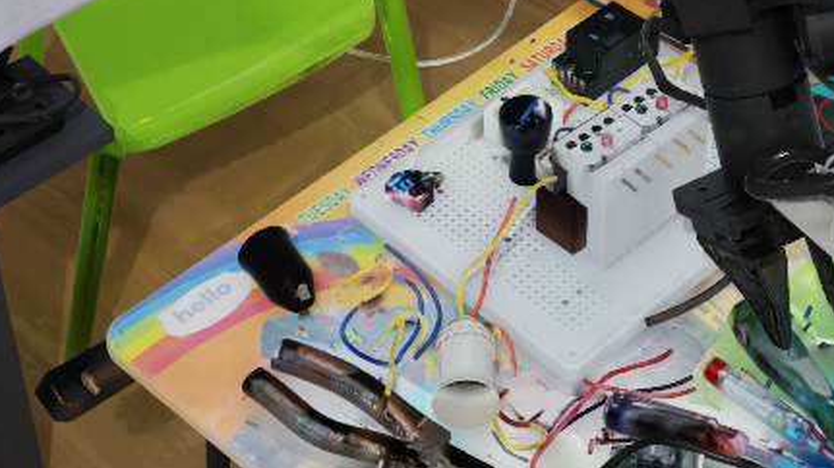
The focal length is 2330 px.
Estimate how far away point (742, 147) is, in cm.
123.7
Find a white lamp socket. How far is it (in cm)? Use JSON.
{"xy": [463, 352], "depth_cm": 131.0}
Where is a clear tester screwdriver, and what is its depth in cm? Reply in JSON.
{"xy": [776, 407], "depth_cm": 130.2}
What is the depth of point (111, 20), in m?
1.675
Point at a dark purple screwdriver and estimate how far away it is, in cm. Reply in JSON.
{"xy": [625, 414], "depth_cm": 129.3}
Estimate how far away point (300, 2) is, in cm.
168.8
